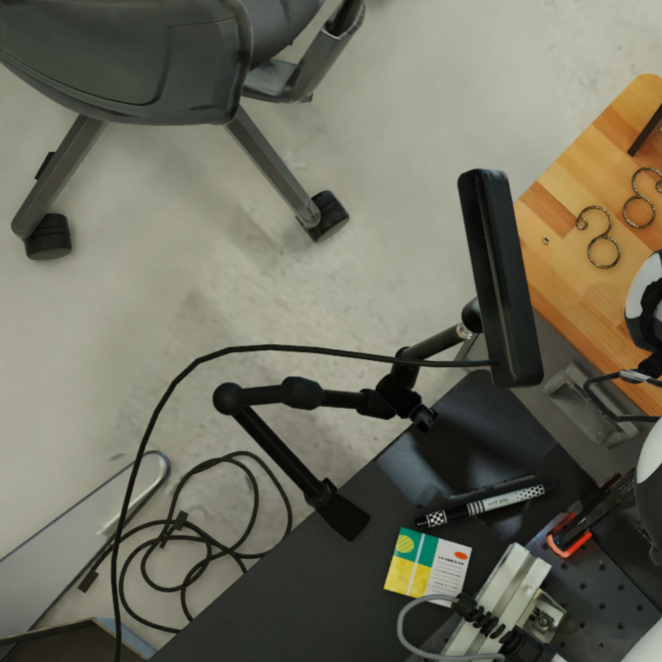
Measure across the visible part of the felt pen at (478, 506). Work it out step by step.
Physical span ~ 13.8 cm
Edge pixels: (414, 525), (554, 485)
Apparent span = sqrt((554 - 414)**2 + (525 - 485)**2) = 146 px
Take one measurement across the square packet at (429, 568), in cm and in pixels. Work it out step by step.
Physical span ~ 7.0 cm
Edge pixels: (392, 557), (464, 578)
Apparent span = sqrt((464 - 392)**2 + (578 - 557)**2) = 75 px
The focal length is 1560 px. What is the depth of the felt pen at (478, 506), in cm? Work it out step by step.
Depth = focal length * physical span / apparent span = 1560 * 13.8 / 146 = 147.5 cm
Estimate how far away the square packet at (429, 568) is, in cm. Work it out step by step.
Depth = focal length * physical span / apparent span = 1560 * 7.0 / 75 = 145.6 cm
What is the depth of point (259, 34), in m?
1.779
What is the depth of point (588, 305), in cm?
167.9
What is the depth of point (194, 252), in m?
2.238
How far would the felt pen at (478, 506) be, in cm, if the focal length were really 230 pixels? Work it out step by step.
Depth = focal length * physical span / apparent span = 230 * 13.8 / 146 = 21.7 cm
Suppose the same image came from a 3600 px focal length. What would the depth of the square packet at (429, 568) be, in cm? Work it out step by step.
Depth = focal length * physical span / apparent span = 3600 * 7.0 / 75 = 336.0 cm
